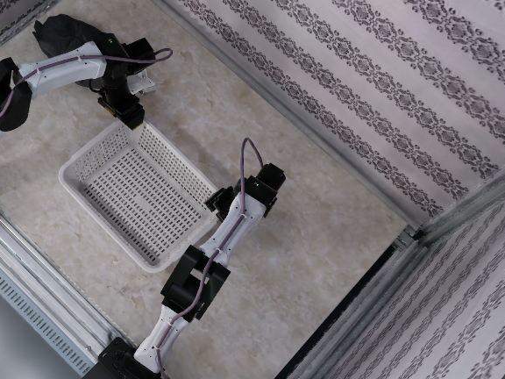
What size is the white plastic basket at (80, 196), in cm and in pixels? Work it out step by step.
True size ≈ 35.5 cm
Opposite edges: (91, 139), (195, 243)
Size in pixels = sqrt((195 - 91)^2 + (243 - 139)^2) = 147 px
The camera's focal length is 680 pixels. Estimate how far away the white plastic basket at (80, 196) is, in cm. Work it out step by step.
Distance from the camera = focal length * true size / size in pixels = 680 * 35.5 / 147 = 164.2 cm
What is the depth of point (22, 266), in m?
1.626
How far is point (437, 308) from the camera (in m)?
1.194
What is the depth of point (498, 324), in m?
0.833
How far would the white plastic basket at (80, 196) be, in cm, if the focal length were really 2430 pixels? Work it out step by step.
Distance from the camera = focal length * true size / size in pixels = 2430 * 35.5 / 147 = 586.8 cm
